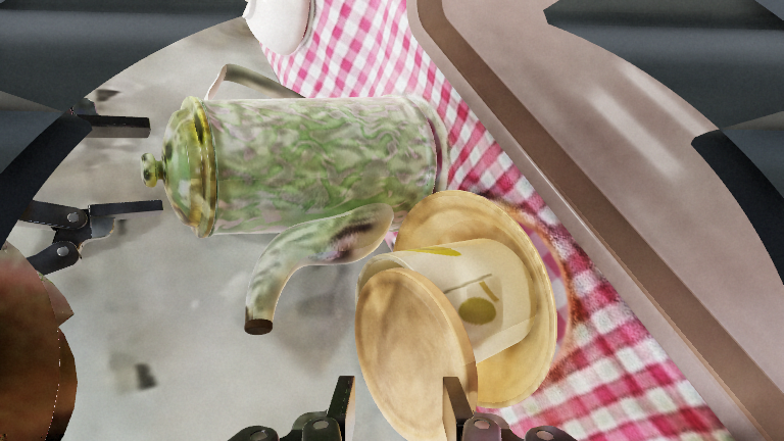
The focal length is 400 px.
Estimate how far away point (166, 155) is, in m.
0.25
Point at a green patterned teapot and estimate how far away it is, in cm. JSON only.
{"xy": [292, 165], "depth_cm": 26.5}
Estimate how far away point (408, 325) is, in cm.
21.6
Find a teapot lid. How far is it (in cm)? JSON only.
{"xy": [187, 174], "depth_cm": 24.1}
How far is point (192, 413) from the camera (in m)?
0.25
